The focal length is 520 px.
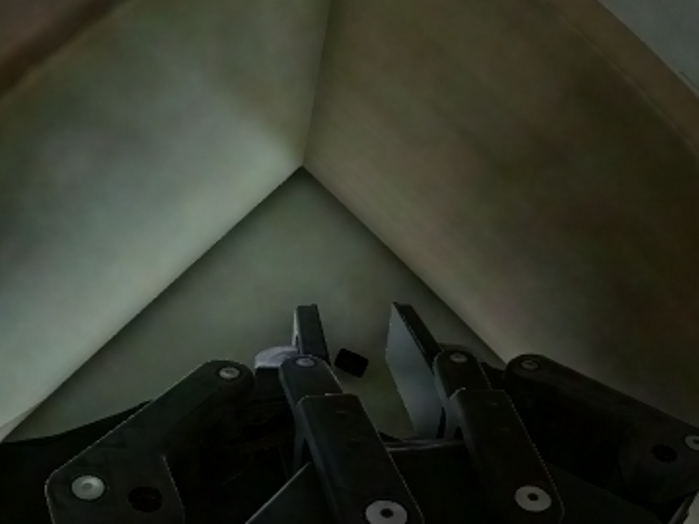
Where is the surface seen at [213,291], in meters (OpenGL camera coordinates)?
(-0.051, -0.011, -0.191)

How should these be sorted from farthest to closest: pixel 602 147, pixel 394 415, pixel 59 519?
pixel 394 415
pixel 602 147
pixel 59 519

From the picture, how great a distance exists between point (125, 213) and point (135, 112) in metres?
0.035

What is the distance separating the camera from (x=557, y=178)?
0.104m

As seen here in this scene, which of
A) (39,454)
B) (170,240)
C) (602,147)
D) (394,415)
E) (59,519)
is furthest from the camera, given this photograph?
(394,415)

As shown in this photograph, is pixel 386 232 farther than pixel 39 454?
Yes

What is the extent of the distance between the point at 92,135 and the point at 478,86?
76 mm

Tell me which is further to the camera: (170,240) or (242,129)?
(170,240)

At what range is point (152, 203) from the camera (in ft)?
0.399

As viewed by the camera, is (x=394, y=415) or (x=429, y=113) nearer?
(x=429, y=113)

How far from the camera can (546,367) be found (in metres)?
0.126

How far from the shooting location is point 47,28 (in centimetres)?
5.4

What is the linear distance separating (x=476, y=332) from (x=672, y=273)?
11.1cm

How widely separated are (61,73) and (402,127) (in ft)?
0.299

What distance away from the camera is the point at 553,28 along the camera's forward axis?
76 mm

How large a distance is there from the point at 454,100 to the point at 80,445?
0.415ft

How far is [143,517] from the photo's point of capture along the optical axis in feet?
0.225

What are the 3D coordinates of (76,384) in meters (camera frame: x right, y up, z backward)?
(-0.101, -0.049, -0.174)

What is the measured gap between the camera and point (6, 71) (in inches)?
2.10

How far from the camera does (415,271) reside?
8.01 inches

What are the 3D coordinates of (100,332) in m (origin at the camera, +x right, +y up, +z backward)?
(-0.085, -0.026, -0.164)

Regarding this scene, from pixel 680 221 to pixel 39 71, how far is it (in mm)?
110

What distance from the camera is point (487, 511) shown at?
0.078 meters
